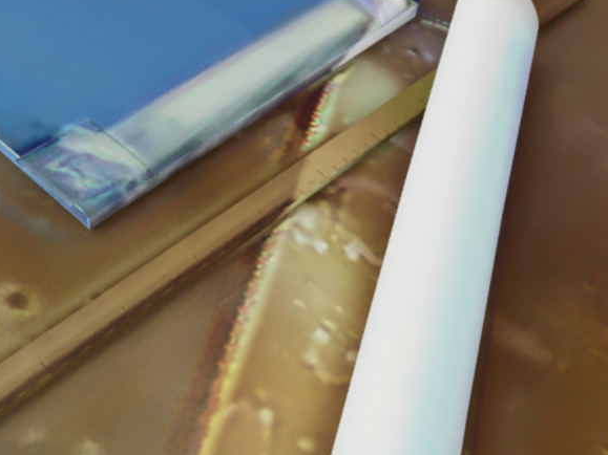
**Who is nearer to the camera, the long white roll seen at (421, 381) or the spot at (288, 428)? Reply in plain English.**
The long white roll seen at (421, 381) sits closer.

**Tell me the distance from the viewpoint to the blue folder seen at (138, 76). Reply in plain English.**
0.540 m or so.

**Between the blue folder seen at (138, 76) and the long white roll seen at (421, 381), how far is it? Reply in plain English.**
~0.293 m

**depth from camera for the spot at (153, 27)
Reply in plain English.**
Roughly 0.571 m.

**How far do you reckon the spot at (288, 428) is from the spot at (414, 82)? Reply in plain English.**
Around 0.280 m, point to point.

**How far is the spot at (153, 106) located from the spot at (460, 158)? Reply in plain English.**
It's about 0.201 m.

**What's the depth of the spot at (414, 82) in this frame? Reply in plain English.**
Depth: 0.580 m.

